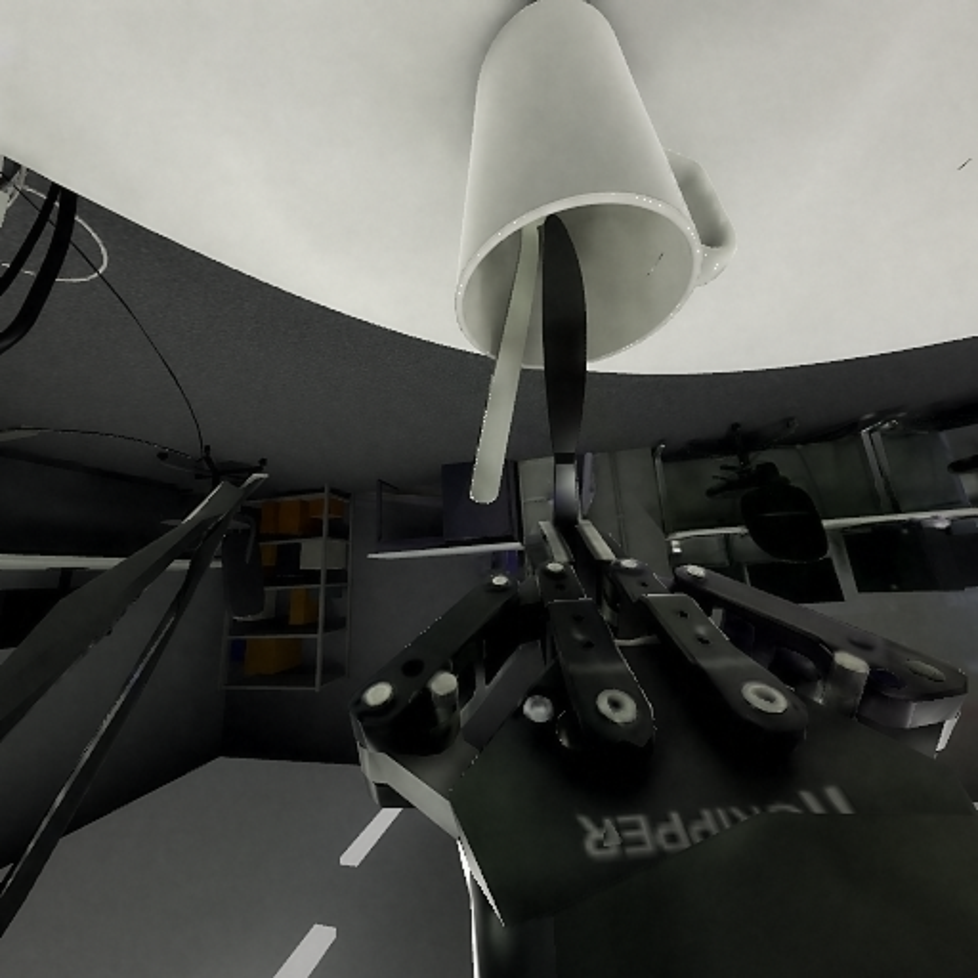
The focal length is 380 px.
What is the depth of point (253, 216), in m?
0.22
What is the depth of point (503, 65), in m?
0.14
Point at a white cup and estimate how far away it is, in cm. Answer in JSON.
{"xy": [547, 96], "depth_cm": 11.9}
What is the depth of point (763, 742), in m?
0.06
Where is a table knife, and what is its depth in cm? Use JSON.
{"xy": [570, 358], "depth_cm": 14.8}
